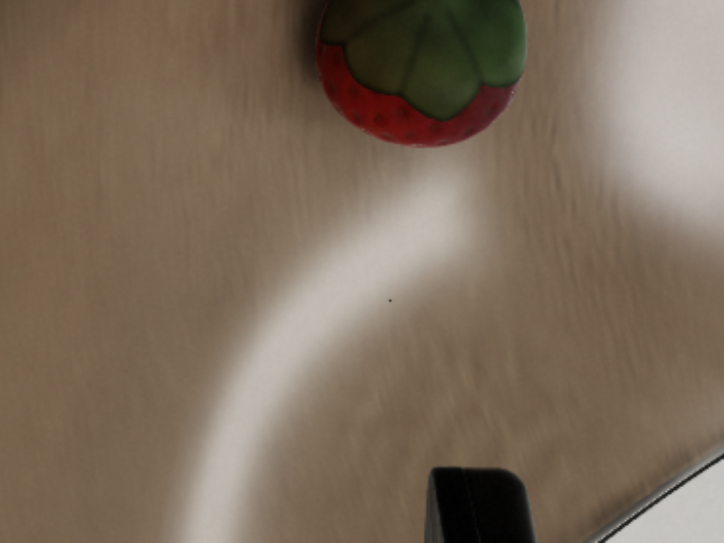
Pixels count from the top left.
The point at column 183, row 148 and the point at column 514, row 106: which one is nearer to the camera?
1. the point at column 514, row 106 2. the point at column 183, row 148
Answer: 2
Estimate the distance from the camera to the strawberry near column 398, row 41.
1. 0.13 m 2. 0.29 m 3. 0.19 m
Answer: 3
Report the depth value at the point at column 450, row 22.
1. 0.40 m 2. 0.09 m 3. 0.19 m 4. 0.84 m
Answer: 3
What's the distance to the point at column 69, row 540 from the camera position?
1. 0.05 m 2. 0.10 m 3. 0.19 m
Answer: 3
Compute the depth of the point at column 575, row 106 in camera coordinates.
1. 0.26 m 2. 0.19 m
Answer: 1
